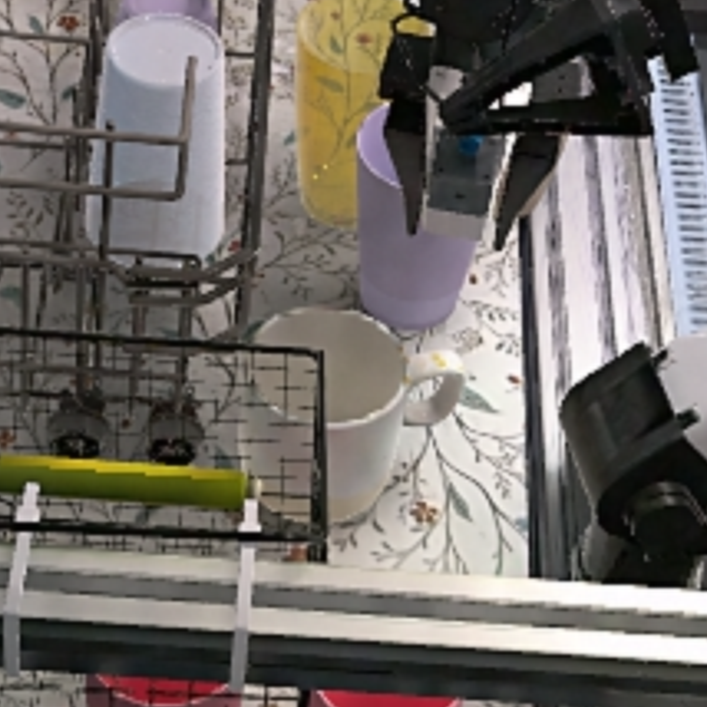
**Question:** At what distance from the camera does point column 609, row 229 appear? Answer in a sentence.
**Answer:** It's 1.39 m away.

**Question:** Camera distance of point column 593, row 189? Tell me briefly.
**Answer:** Estimated at 1.43 m.

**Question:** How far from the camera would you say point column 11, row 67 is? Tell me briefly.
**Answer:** About 1.45 m from the camera.

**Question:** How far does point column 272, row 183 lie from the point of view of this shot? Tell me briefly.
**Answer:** Estimated at 1.39 m.

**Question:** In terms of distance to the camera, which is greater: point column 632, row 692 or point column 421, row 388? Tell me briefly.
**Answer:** point column 421, row 388

